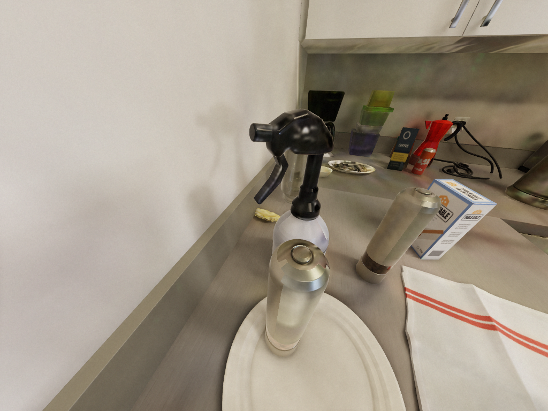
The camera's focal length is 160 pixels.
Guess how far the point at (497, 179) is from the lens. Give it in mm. ~791 millimeters.
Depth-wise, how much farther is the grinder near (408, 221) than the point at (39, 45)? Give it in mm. ~139 millimeters.
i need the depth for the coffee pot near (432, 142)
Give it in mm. ~823 millimeters.
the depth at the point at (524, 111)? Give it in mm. ~796 millimeters.
